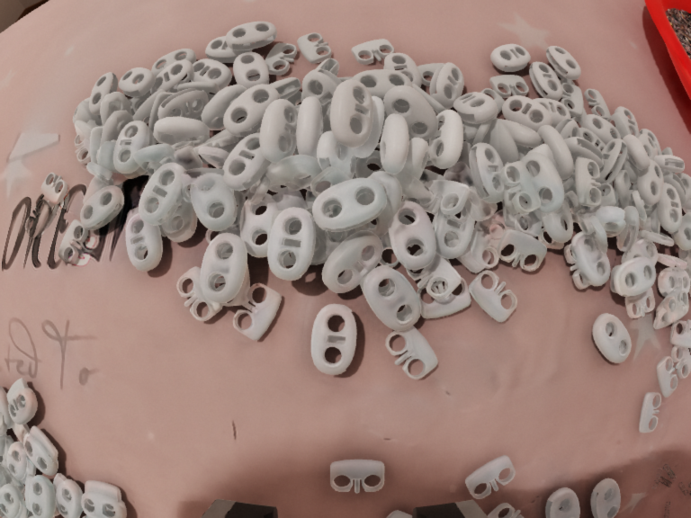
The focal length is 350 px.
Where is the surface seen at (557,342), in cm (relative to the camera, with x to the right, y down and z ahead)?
(7.7, 3.0, 11.1)

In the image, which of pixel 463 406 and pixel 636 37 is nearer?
pixel 463 406

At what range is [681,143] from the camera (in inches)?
5.10

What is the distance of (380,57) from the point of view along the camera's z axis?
13.3 cm

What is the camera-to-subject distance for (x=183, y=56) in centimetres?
13.2

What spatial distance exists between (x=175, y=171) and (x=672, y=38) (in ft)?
0.88

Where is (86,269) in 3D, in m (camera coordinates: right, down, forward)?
(-0.104, 0.004, 0.116)

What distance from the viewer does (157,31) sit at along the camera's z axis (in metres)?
0.14

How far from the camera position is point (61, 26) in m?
0.15

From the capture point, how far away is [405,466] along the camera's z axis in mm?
103

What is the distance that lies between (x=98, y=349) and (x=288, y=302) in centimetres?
7.9

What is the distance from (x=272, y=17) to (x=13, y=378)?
213mm

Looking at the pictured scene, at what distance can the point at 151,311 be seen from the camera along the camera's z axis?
0.370 feet

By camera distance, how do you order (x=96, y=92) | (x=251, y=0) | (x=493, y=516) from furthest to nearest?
(x=251, y=0) → (x=96, y=92) → (x=493, y=516)

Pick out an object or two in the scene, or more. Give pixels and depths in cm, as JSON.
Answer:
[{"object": "white insert", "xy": [359, 473], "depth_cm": 9.9}]

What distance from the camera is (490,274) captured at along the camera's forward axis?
0.376 feet

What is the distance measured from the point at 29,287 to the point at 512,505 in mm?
219

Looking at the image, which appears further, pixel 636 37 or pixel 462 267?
pixel 636 37
